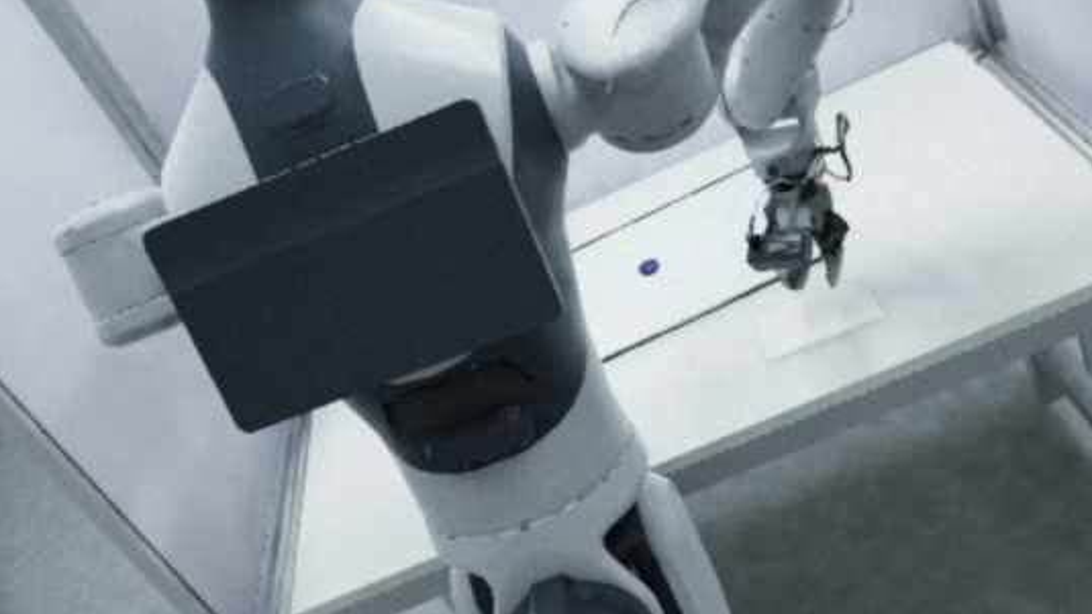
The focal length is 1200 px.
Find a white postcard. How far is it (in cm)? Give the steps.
Location: (844, 300)
Endpoints: (761, 338), (871, 295)
Apparent size = √((871 - 761)² + (338 - 295)²) = 118 px
True size ≈ 14.0 cm
Distance from the camera = focal length · true size / apparent size = 1200 · 14.0 / 118 = 142.4 cm
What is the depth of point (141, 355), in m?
1.52
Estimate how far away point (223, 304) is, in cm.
89.4
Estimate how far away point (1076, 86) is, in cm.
154.5
